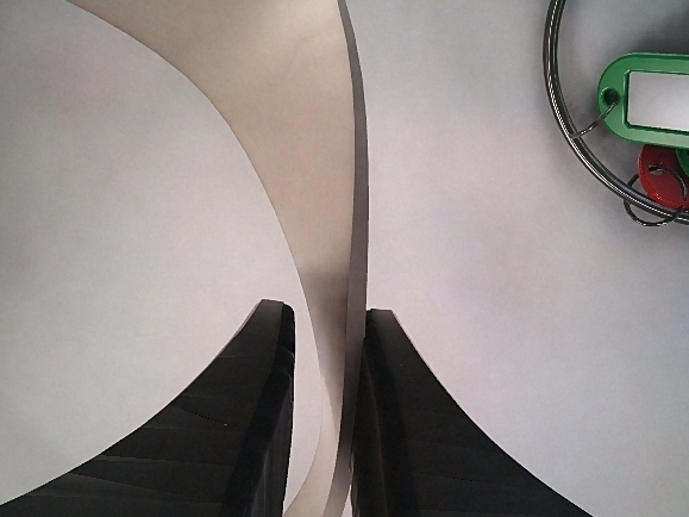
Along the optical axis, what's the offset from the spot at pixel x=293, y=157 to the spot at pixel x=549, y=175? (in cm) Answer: 8.7
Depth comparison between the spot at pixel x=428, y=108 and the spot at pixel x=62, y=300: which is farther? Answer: spot at pixel x=62, y=300
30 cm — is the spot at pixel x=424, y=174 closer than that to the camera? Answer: yes
